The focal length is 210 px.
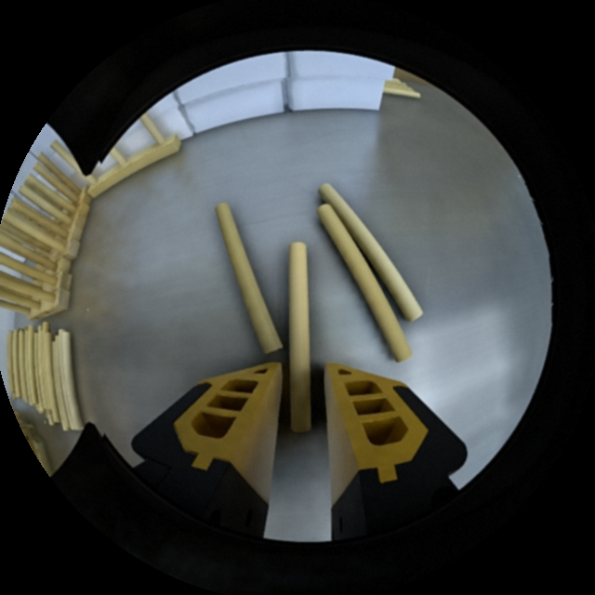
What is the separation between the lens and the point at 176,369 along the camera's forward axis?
9.9 centimetres

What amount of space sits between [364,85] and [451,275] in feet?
0.628

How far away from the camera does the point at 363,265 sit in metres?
0.098

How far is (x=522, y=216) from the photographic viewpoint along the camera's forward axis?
4.48 inches

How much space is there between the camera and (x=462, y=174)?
0.411 feet

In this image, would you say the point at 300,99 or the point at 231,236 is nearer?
the point at 231,236

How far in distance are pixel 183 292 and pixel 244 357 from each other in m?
0.052

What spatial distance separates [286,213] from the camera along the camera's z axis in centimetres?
11.9

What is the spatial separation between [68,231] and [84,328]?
0.391ft

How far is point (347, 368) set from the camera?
80mm

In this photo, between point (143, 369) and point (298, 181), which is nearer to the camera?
point (143, 369)

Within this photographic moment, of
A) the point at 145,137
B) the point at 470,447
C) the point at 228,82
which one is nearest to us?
the point at 470,447

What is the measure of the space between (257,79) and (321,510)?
0.313 m

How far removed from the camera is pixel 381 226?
0.114 m

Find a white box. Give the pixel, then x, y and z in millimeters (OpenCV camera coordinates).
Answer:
(258,99), at (-36, -183, 132)

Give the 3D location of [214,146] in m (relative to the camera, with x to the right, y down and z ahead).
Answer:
(-0.074, -0.134, 0.144)

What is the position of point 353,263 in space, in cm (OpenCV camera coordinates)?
(2.7, -1.7, 9.9)

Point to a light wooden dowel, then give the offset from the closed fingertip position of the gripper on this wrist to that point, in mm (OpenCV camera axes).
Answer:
(295, 262), offset (-3, -51, 7)

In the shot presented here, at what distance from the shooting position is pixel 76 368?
0.331ft
